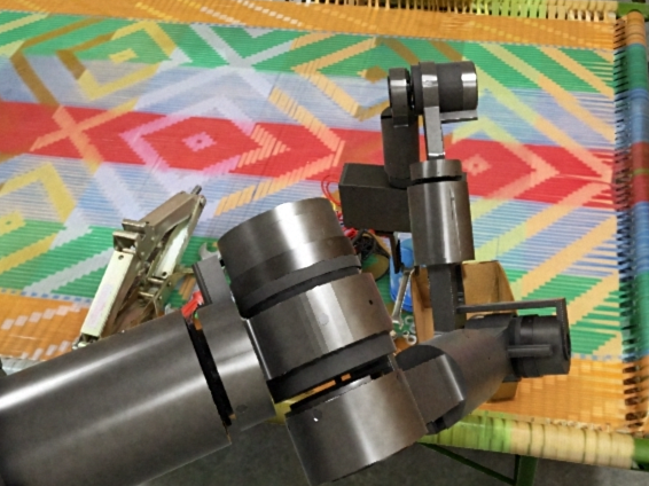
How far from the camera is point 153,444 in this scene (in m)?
0.487

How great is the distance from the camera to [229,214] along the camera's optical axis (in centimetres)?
150.2

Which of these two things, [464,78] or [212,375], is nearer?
[212,375]

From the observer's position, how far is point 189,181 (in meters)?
1.574

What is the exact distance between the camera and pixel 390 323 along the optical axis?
0.530 m

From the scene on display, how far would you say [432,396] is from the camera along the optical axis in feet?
1.957

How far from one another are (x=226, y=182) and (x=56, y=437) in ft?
3.638

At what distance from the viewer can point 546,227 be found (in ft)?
4.556

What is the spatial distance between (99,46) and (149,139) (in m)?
0.390

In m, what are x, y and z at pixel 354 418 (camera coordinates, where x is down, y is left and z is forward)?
(0.108, -0.019, 0.495)

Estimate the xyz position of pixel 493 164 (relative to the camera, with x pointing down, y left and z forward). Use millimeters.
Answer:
(-153, -329, 1510)

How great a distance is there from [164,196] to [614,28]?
42.54 inches

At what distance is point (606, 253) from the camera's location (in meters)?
1.333

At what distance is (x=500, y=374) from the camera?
0.731m

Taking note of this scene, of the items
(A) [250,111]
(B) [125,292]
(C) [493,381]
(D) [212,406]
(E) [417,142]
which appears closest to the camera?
(D) [212,406]

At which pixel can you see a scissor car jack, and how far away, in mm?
[158, 240], 1322 mm

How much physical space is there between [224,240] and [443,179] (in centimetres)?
41.9

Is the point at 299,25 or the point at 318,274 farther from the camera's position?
the point at 299,25
